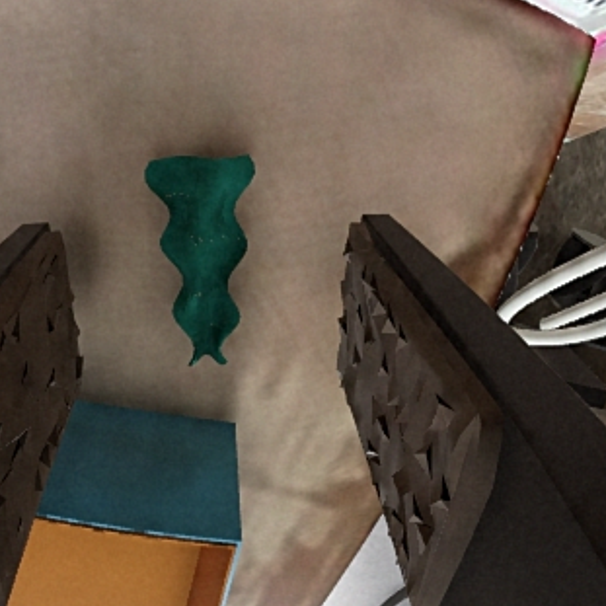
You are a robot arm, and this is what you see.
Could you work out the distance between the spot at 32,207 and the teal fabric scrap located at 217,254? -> 0.034 m
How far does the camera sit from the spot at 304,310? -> 0.106 m
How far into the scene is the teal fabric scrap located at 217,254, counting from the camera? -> 0.096 m
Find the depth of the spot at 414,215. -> 0.101 m
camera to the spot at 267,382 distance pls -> 0.112 m
